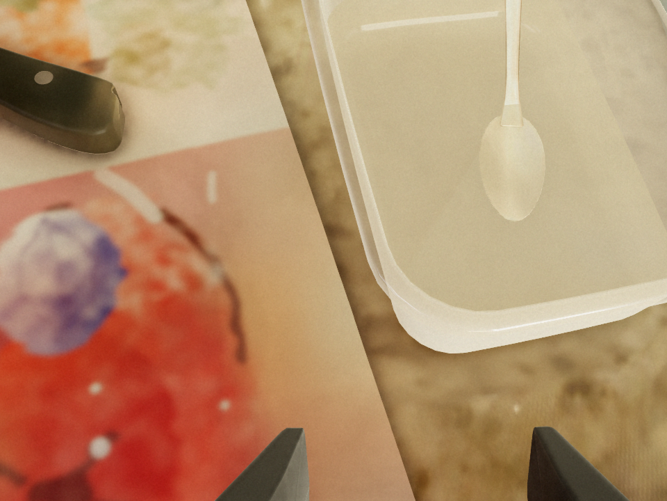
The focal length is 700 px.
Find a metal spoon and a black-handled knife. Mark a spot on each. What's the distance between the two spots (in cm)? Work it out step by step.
Metal spoon: at (515, 25), depth ~ 22.9 cm
Black-handled knife: at (30, 83), depth ~ 21.5 cm
Difference in the image plane ~ 15.4 cm
Depth difference = 22.9 - 21.5 = 1.4 cm
Straight-line distance = sqrt(difference in the image plane**2 + depth difference**2) = sqrt(15.4**2 + 1.4**2) = 15.5 cm
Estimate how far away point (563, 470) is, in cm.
8.9
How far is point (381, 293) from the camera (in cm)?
21.4
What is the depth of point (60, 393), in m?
0.19
